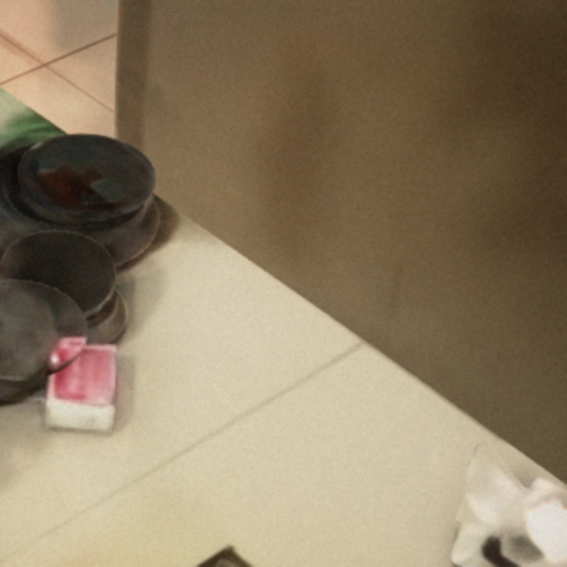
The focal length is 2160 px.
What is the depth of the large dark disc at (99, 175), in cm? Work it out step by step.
Actual span ≈ 7.9 cm
Opposite edges: (17, 175), (155, 175)
Span in the image = 155 − 17 = 138 px
Distance = focal length × actual span ÷ span in the image = 2160 × 7.9 ÷ 138 = 123.7 cm
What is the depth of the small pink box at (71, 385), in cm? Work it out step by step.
Actual span ≈ 3.6 cm
Opposite edges: (45, 384), (114, 387)
Span in the image = √((114 − 45)² + (387 − 384)²) = 69 px
Distance = focal length × actual span ÷ span in the image = 2160 × 3.6 ÷ 69 = 112.7 cm
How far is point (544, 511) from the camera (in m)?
1.038
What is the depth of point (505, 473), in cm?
104.5
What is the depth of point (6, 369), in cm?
110.8
